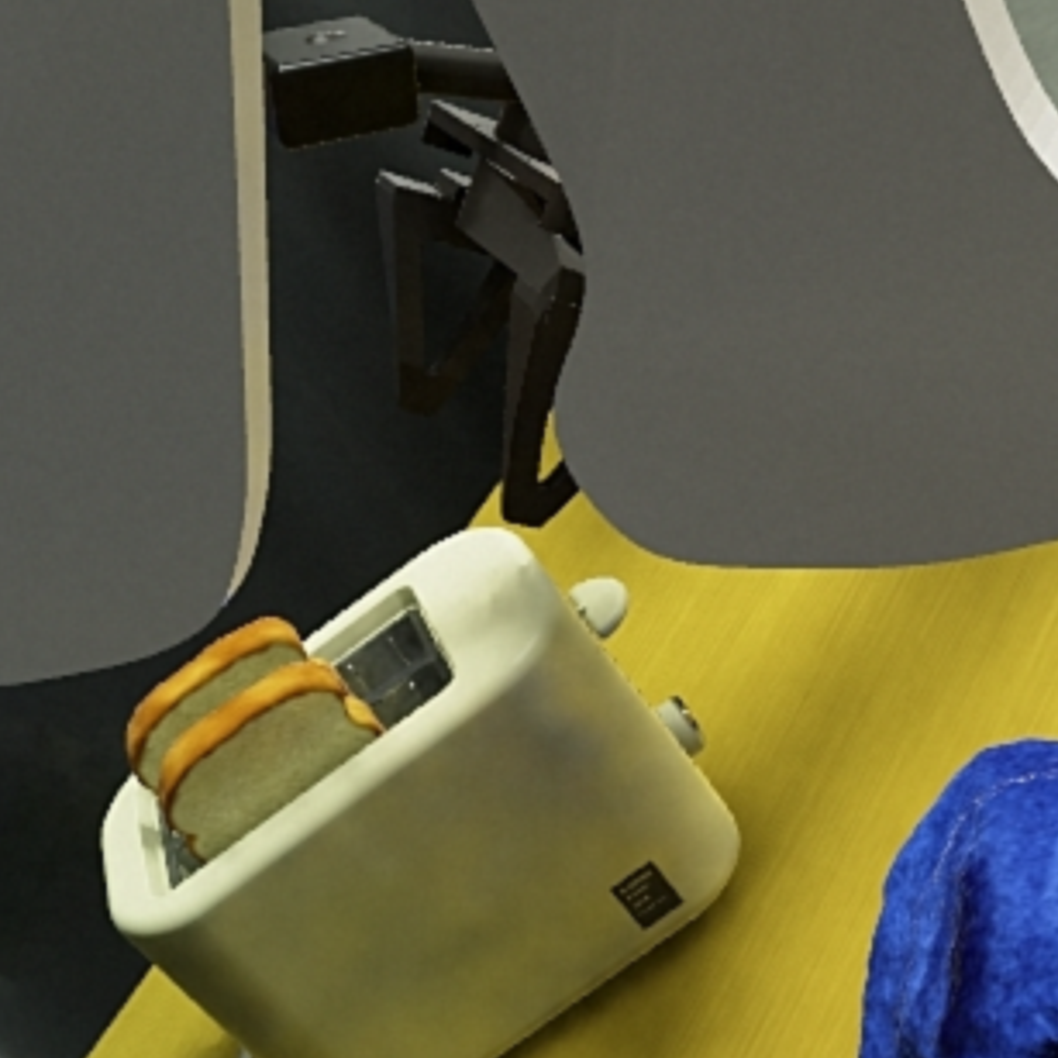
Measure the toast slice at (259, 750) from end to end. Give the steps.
Physical span ≈ 8.3 cm
Endpoints: (165, 820), (340, 692)
Span in the image = sqrt((340 - 165)^2 + (820 - 692)^2) = 217 px
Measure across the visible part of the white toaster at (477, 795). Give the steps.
Physical span ≈ 21.7 cm
Endpoints: (196, 1004), (630, 682)
Span in the image = sqrt((630 - 196)^2 + (1004 - 682)^2) = 540 px
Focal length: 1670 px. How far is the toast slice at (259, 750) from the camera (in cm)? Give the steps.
Depth = focal length * physical span / span in the image = 1670 * 8.3 / 217 = 63.9 cm
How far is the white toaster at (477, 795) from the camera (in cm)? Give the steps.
Depth = focal length * physical span / span in the image = 1670 * 21.7 / 540 = 67.1 cm
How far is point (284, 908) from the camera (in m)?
0.65
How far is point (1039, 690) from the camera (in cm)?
69.8
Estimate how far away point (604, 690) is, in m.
0.66
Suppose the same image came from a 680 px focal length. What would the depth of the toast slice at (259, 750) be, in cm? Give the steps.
Depth = focal length * physical span / span in the image = 680 * 8.3 / 217 = 26.0 cm
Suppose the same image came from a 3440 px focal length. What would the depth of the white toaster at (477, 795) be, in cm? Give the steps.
Depth = focal length * physical span / span in the image = 3440 * 21.7 / 540 = 138.2 cm
